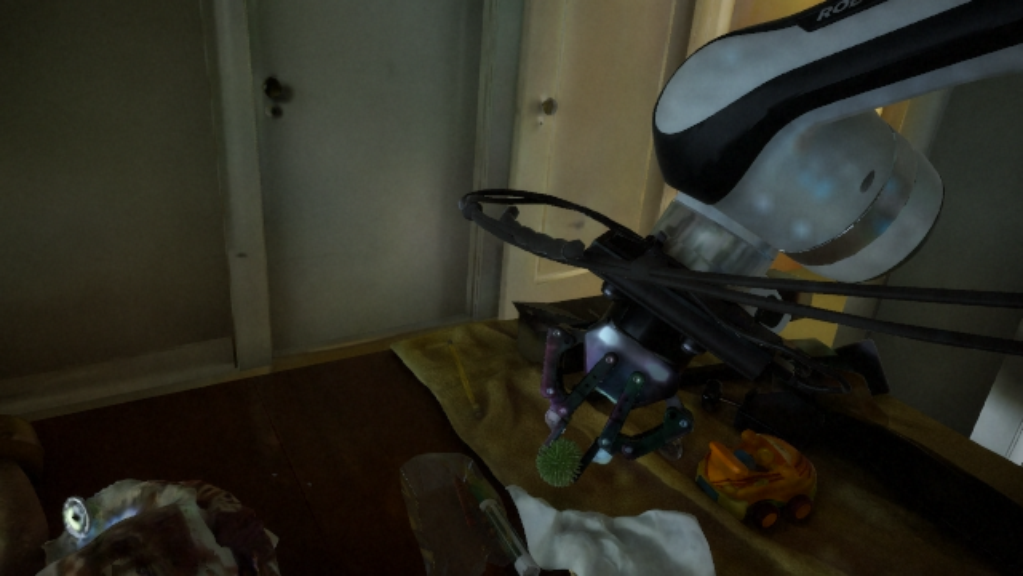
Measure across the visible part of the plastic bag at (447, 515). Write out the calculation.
Real span ≈ 8.8 cm
Edge pixels: (410, 526), (501, 499)
Span in the image = √((501 − 410)² + (526 − 499)²) = 95 px
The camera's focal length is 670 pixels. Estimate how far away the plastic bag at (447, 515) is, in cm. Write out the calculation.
Distance from the camera = focal length × real span ÷ span in the image = 670 × 8.8 ÷ 95 = 62.1 cm
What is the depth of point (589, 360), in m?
0.533
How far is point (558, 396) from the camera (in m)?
0.545
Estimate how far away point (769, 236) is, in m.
0.402
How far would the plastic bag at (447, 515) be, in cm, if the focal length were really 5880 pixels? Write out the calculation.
Distance from the camera = focal length × real span ÷ span in the image = 5880 × 8.8 ÷ 95 = 544.7 cm
